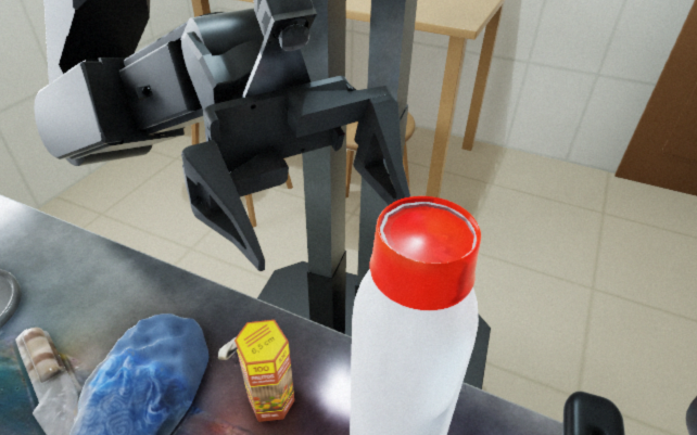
**Question:** Which has more distance from the camera: pixel (404, 283) or the black pan at (586, 424)?
**Answer:** The black pan at (586, 424).

**Question:** Please tell me the depth of the blue cloth at (121, 385) as seen from the camera. Report lengths in cm. A rough figure will do. Say it as you would aloud.
**Answer:** Thirty-seven centimetres.

**Question:** Compared with pixel (116, 120), is the wafer roll at (48, 380) farther from the camera? True or false?
**Answer:** False.

**Question:** Is pixel (643, 336) more distant from the camera than 100 centimetres? True or false?
**Answer:** True.

**Question:** Is pixel (577, 348) nearer the camera than pixel (318, 397) is? True or false?
**Answer:** False.

**Question:** How far off is pixel (43, 92) from whoever took this picture, in cm? A rough figure will do. Say it as you would aloud.
**Answer:** Fifty-four centimetres.

**Question:** What is the distance between the camera and pixel (211, 311), in cm? A rough figure will do. Say it as you would aloud.
**Answer:** Forty-six centimetres.

**Question:** Can you estimate how far the wafer roll at (48, 380) is from the black pan at (586, 424), in cm? A rough figure will do. Say it as you would aloud.
**Answer:** Forty centimetres.

